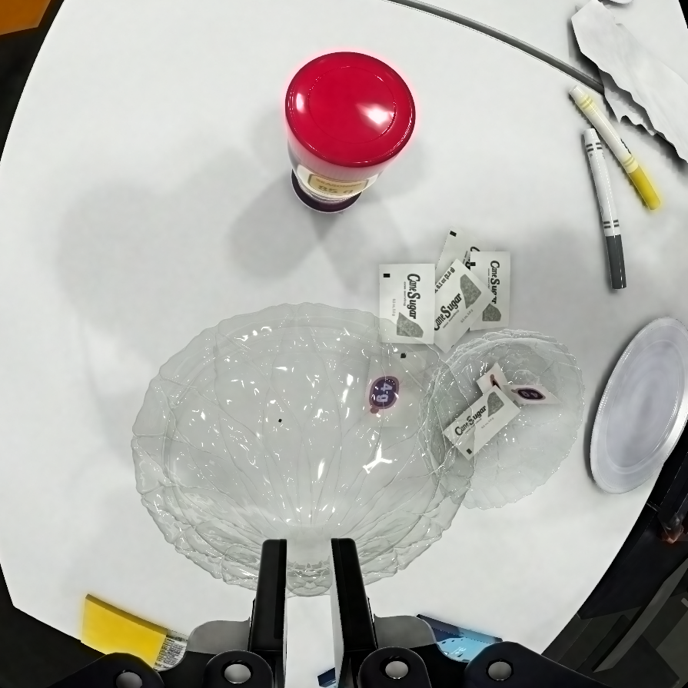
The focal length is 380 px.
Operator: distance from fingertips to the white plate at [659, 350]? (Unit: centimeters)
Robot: 40
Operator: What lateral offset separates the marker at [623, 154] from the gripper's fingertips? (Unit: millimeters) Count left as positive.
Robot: -287
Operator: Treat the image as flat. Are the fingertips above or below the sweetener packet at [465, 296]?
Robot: Below
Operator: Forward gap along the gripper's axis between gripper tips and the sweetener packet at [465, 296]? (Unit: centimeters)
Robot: 16
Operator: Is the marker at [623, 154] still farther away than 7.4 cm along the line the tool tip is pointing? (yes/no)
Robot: Yes
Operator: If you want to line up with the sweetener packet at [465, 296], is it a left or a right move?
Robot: right
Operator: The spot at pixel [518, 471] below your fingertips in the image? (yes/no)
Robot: No
